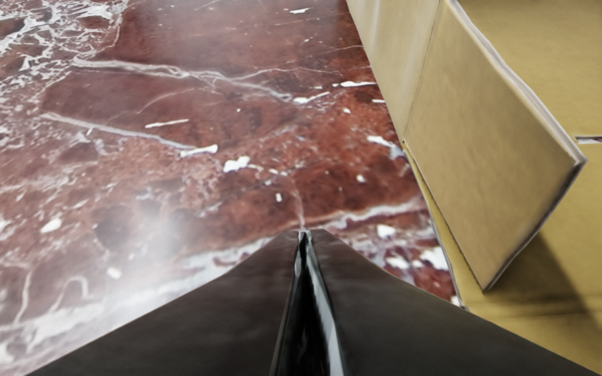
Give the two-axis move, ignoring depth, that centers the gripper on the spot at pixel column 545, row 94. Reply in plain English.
To face the spot at pixel column 545, row 94 head-on, the hand should translate 0.093 metres to the right and 0.026 metres up.

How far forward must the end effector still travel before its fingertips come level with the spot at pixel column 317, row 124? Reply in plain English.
The along-axis distance from the fingertips to the spot at pixel column 317, row 124 works out to 0.062 metres.

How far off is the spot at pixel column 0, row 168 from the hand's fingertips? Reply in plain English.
Measured from the fingertips, the spot at pixel column 0, row 168 is 0.110 metres away.

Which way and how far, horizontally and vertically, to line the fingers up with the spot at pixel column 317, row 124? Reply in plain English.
The gripper is lined up with the spot at pixel column 317, row 124 once it moves 0.005 metres to the right and 0.016 metres up.

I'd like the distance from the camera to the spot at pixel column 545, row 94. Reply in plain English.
The camera is separated from the spot at pixel column 545, row 94 by 0.130 metres.

